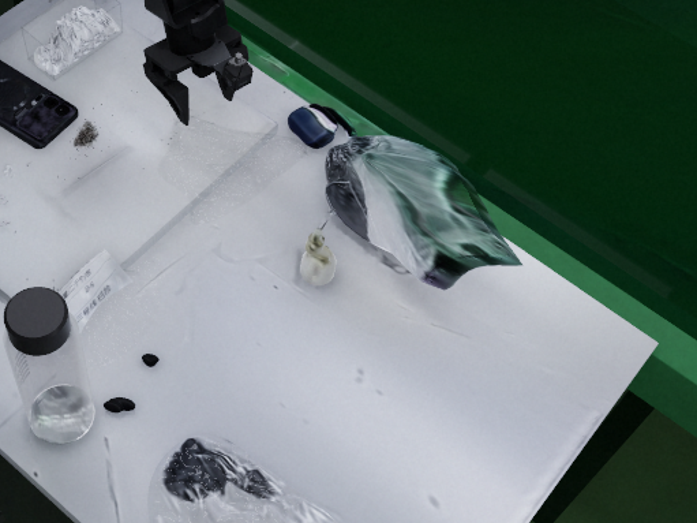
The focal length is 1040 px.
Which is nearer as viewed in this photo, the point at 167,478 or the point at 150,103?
the point at 167,478

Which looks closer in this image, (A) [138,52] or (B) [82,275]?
(B) [82,275]

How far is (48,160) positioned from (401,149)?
0.440 metres

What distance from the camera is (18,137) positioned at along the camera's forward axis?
129.5 cm

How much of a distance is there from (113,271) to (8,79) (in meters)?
0.340

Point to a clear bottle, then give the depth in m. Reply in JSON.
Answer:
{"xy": [60, 398], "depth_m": 1.013}

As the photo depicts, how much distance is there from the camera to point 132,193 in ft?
4.185

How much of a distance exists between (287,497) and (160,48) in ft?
1.755

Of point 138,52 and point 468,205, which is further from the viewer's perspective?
point 138,52

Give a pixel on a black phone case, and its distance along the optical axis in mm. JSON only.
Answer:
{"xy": [36, 120], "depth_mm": 1301}

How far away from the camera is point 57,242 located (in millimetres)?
1225

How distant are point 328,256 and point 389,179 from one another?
11.5 centimetres

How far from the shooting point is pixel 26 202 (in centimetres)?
124.9

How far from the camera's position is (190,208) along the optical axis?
50.76 inches

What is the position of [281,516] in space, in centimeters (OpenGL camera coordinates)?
(-7.0, -26.6, -109.1)

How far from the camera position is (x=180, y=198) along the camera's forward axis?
128.0 cm

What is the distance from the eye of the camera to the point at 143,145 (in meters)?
1.317

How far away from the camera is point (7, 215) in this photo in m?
1.236

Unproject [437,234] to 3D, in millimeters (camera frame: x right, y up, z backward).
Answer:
(100, 31, -1191)
